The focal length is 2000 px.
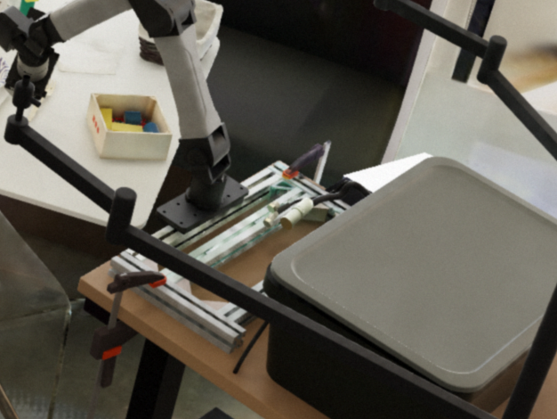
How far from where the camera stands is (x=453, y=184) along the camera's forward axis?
11.672 ft

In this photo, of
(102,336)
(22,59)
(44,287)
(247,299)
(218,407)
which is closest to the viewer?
(247,299)

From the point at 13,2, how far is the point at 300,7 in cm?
86.3

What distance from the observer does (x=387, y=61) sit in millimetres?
4754

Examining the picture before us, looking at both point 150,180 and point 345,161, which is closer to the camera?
point 150,180

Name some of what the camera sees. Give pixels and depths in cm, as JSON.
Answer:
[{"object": "wooden box", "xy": [114, 147], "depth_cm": 376.9}]

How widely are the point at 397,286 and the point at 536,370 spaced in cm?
40.2

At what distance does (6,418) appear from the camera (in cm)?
415.6

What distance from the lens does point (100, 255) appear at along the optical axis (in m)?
4.724

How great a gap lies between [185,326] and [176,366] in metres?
0.409

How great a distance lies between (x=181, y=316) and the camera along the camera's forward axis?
3.406m

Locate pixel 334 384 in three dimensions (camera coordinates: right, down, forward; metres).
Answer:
(0.091, 0.285, 3.252)

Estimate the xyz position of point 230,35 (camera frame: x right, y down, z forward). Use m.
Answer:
(-0.114, -0.415, 4.761)

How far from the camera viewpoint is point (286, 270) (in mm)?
3218

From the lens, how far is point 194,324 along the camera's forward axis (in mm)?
3395

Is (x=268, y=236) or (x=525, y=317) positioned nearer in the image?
(x=525, y=317)

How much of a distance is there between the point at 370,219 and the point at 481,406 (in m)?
0.371

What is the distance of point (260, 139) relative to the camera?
443.9cm
